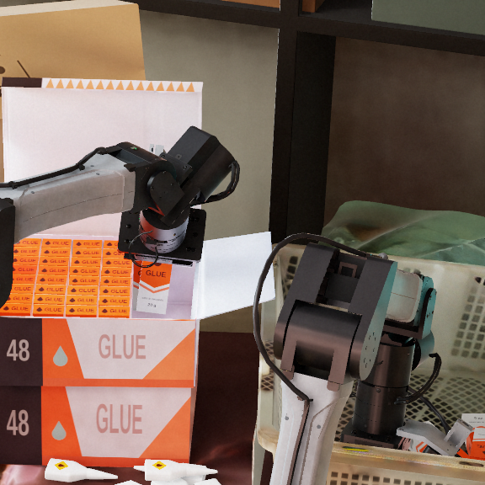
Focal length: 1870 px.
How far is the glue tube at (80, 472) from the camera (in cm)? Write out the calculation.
Actual span ≈ 8.8 cm
Opposite edges: (46, 468), (117, 477)
Span in pixels = √((117 - 46)² + (477 - 468)²) = 72 px
Depth = focal length · actual span / span in pixels = 1870 · 8.8 / 72 = 228.6 cm
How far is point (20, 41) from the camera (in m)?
2.378
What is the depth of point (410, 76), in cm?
303.6
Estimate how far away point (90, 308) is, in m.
2.237
